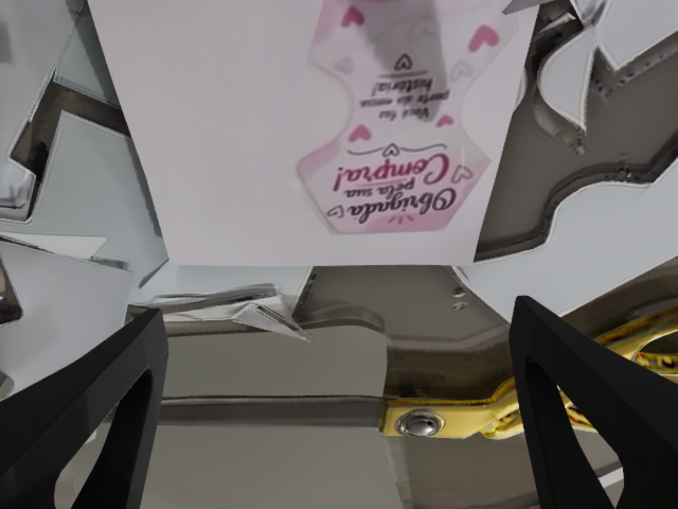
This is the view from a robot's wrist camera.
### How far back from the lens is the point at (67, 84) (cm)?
Around 15.7 centimeters.

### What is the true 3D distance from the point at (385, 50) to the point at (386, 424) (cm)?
Around 14.7 centimeters.

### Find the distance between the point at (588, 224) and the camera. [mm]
Around 189 millimeters.

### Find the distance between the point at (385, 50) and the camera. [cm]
Around 14.0 centimeters.

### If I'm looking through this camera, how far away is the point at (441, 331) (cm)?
Around 22.7 centimeters.

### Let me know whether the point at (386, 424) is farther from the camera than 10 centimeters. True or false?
True.

